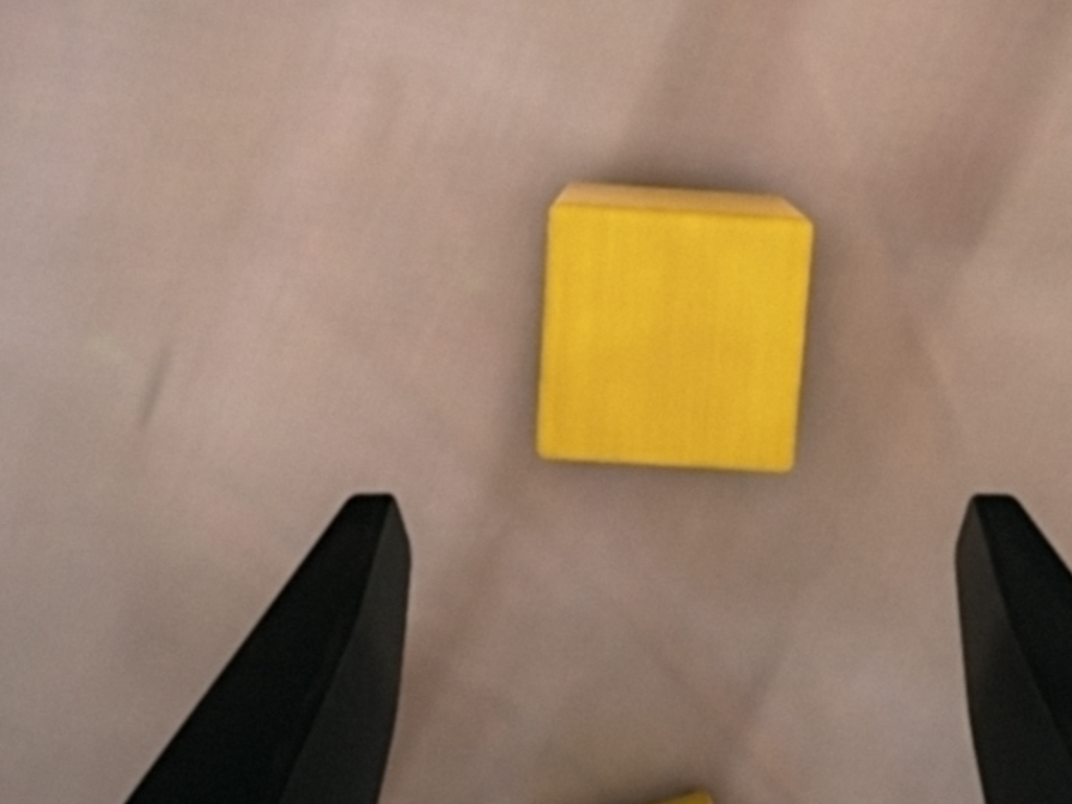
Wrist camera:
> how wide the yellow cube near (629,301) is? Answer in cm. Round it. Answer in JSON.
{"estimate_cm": 3}
